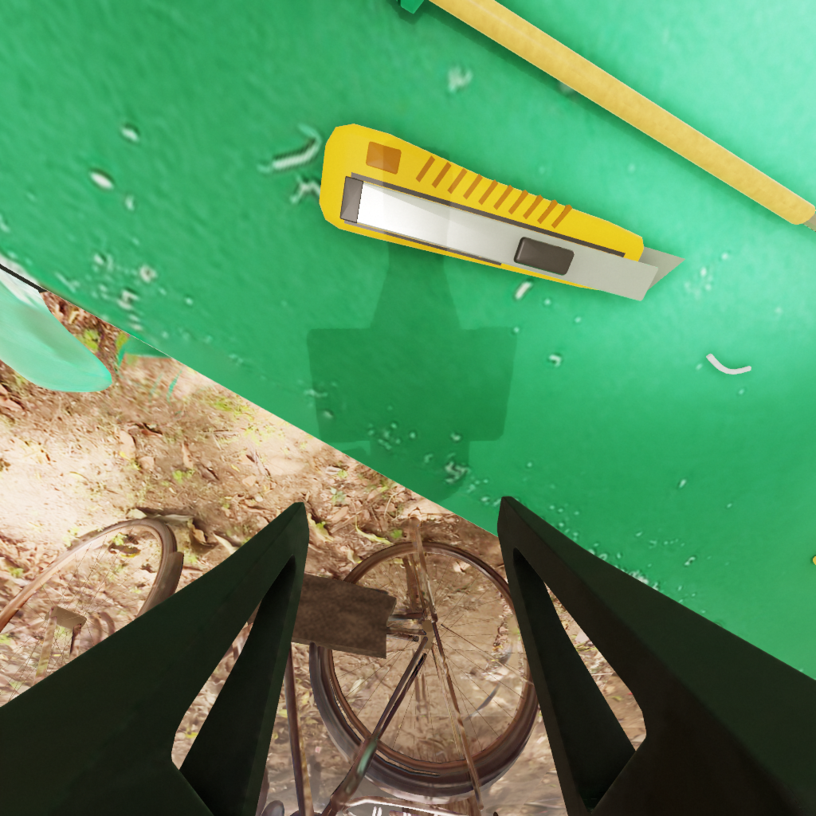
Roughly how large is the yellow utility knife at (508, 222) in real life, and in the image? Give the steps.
Physical size ~ 15.6 cm
Endpoints: (322, 169), (671, 270)
Size in the image = sqrt((671 - 322)**2 + (270 - 169)**2) = 363 px
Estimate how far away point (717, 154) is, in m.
0.132
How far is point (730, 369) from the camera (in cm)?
18.6
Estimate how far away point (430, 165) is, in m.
0.128
